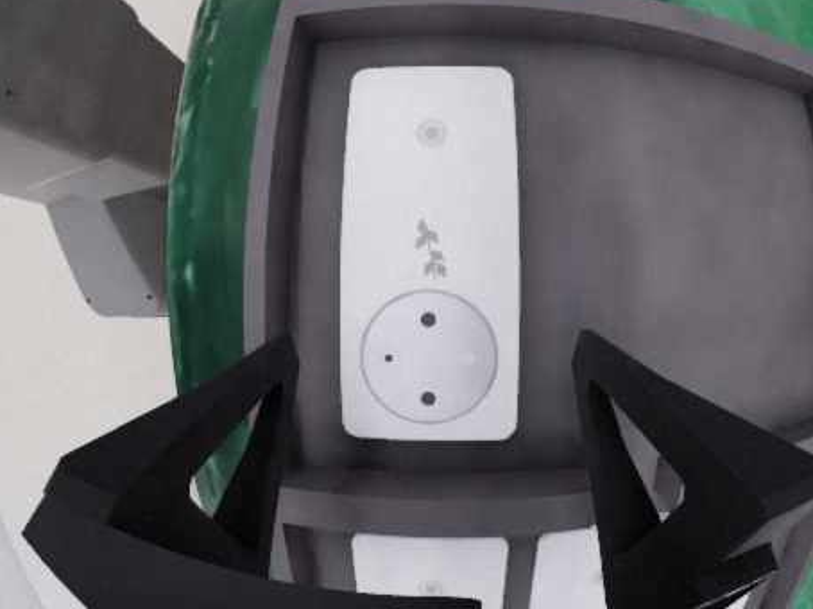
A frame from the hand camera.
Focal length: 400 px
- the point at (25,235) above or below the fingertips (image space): Above.
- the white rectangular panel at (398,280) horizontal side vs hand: Left.
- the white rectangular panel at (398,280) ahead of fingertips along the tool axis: 1.8 in.
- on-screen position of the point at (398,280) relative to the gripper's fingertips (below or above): Above.
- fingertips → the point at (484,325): 1.7 in.
